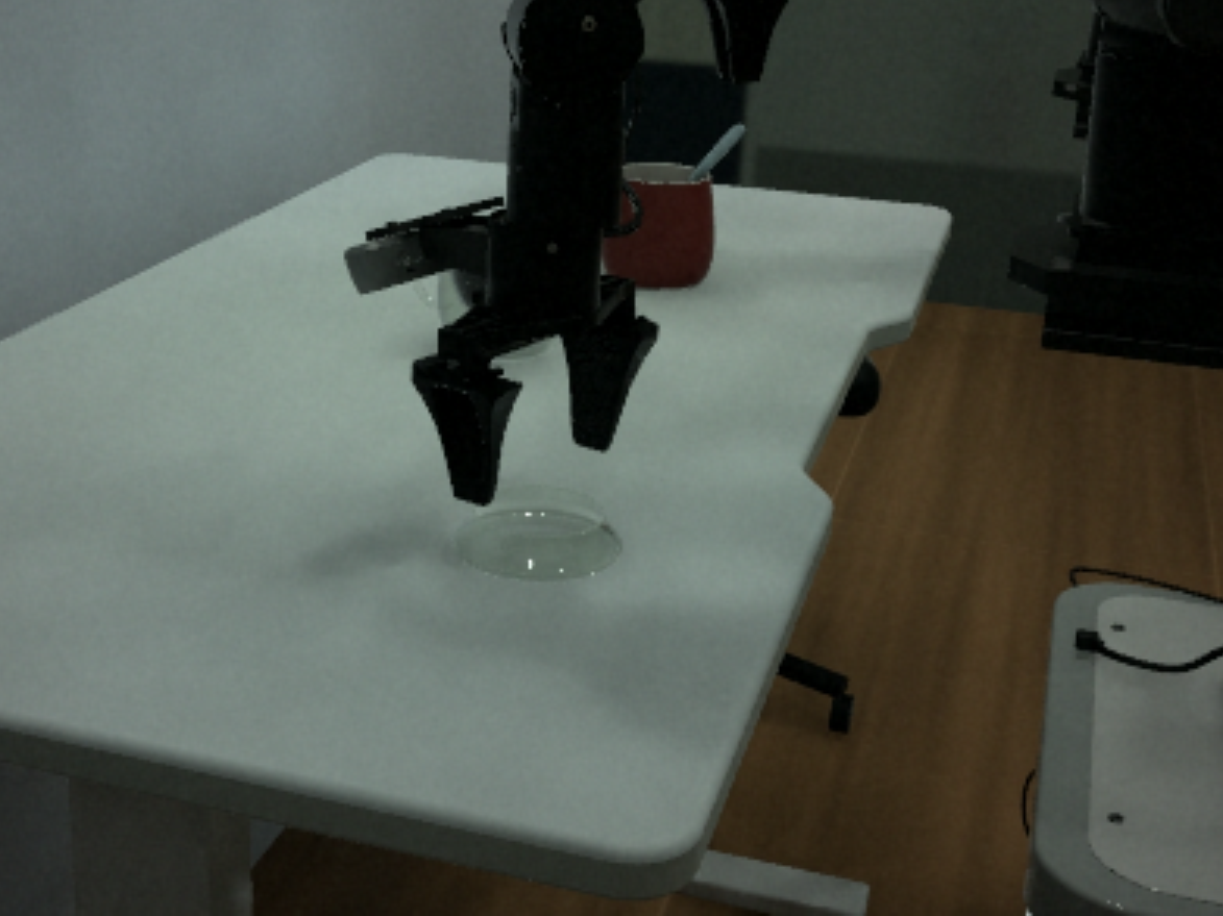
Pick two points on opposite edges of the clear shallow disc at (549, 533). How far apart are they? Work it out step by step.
Physical size ≈ 8.5 cm
Edge pixels: (453, 533), (615, 533)
Apparent size = 615 - 453 = 162 px
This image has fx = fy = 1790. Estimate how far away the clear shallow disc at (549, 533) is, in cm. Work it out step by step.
Depth = focal length * physical size / apparent size = 1790 * 8.5 / 162 = 93.9 cm
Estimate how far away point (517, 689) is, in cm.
80.9
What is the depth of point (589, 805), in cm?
72.0
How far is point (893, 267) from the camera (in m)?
1.529
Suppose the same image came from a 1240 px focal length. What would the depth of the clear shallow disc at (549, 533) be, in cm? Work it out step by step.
Depth = focal length * physical size / apparent size = 1240 * 8.5 / 162 = 65.1 cm
